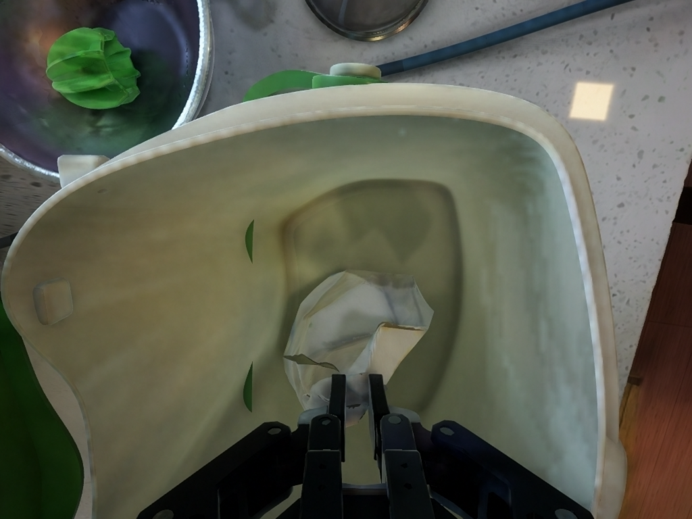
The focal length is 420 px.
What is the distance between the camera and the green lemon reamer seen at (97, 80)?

29.7 centimetres

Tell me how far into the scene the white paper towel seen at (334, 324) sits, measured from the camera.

26.7 centimetres

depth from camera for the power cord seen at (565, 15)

26.8 centimetres

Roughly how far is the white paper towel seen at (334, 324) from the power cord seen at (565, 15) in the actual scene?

24.6 centimetres

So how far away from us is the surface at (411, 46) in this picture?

30.7 centimetres

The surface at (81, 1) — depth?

32.8 centimetres

